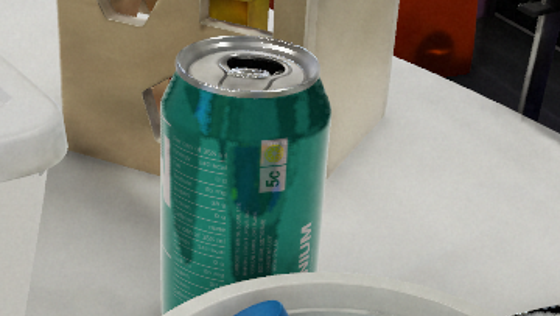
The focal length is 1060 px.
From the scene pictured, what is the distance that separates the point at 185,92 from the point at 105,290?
0.423 ft

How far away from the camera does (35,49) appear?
0.711 meters

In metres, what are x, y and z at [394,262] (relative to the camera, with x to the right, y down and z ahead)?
(0.055, 0.050, 0.506)

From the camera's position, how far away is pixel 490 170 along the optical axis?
59.5 centimetres

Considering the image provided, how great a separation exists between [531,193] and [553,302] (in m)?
0.103

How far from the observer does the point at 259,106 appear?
14.80 inches

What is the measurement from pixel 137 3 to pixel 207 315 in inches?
11.16

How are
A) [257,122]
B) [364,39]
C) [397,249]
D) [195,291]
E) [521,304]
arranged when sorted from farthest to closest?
[364,39], [397,249], [521,304], [195,291], [257,122]

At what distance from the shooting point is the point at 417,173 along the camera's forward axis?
23.10 inches

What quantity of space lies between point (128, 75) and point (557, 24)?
286mm

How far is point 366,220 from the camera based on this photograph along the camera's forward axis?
53.9 cm

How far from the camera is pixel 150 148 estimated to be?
561mm

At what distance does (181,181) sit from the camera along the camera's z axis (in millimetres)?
394

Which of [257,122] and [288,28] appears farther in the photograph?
[288,28]

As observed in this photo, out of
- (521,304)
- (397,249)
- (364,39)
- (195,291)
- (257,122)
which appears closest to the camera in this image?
(257,122)

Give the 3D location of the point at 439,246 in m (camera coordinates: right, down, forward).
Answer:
(0.079, 0.044, 0.520)

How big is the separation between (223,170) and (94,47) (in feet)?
0.633

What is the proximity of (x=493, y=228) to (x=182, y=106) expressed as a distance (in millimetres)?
219

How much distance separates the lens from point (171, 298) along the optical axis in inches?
16.68

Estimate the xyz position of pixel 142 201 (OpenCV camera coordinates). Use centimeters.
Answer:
(-7.0, 2.2, 54.3)

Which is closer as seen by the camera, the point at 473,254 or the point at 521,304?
the point at 521,304

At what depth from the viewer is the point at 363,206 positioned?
0.551 metres
